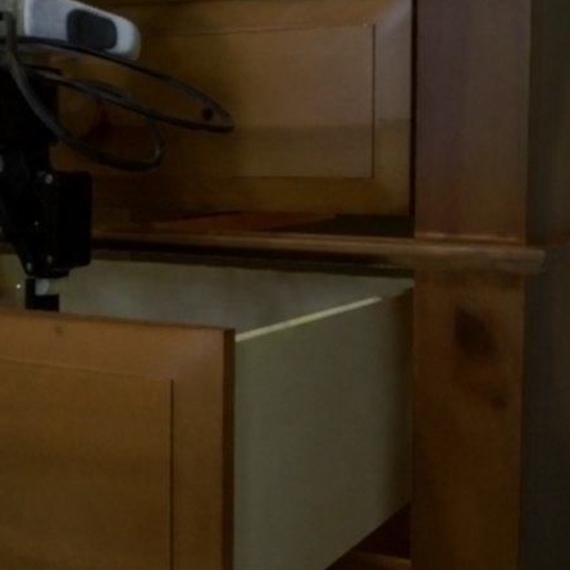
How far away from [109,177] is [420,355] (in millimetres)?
281

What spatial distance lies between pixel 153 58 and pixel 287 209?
15.6cm

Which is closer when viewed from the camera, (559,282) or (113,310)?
(559,282)

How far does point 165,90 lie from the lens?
774 millimetres

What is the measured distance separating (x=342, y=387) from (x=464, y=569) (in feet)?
0.52

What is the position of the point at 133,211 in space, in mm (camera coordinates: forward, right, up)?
(1326, -192, 93)

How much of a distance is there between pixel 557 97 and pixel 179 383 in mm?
378

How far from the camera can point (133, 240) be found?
78.7 cm

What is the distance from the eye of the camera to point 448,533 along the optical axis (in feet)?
2.35

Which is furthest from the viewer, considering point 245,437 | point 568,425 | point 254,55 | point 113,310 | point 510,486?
point 113,310

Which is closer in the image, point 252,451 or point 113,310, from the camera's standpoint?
point 252,451

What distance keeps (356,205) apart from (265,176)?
0.07 m

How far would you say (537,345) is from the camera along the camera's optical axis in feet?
2.34

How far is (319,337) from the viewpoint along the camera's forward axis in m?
0.64

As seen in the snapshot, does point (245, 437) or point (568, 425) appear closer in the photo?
point (245, 437)

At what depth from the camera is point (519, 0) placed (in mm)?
649

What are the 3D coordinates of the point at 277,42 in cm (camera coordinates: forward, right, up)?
(72.8, -0.5, 17.1)

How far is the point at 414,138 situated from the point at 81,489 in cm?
32.8

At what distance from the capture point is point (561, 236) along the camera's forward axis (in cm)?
74.6

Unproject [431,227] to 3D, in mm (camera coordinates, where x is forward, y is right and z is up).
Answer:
(695, 98, 39)

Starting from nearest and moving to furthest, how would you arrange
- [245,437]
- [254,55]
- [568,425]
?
1. [245,437]
2. [254,55]
3. [568,425]

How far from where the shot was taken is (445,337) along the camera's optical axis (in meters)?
0.70

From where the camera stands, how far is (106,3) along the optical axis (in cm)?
79.5
